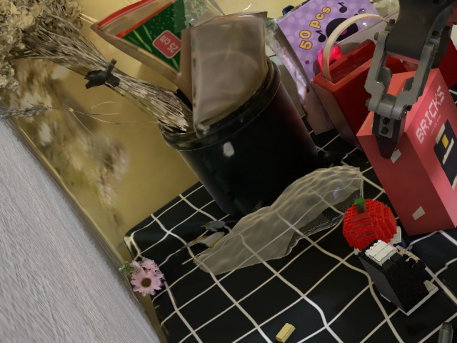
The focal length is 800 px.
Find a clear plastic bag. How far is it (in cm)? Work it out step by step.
Pixel: (340, 186)
Opposite edges: (212, 274), (359, 171)
Size in the image = sqrt((359 - 212)**2 + (274 - 171)**2) = 179 px
Actual size ~ 16.8 cm
Depth = focal length * actual size / size in the image = 800 * 16.8 / 179 = 75.1 cm
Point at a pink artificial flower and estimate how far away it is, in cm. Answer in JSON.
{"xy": [146, 284], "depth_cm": 78.1}
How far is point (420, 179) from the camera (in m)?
0.620
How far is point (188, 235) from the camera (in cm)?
84.0
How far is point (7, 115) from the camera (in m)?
0.695
